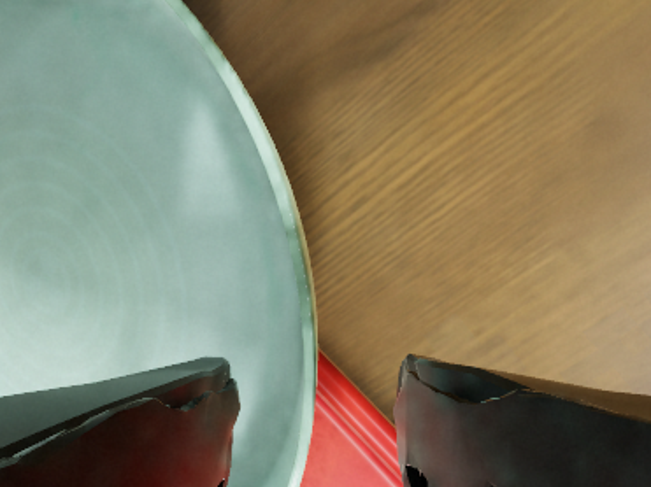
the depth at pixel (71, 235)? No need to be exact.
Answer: Looks like 13 cm.
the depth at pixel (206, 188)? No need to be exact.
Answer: Looks like 11 cm.
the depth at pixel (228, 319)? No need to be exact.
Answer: Looks like 11 cm.
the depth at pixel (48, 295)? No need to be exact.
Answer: Looks like 13 cm.
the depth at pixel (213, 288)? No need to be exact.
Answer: Looks like 11 cm.
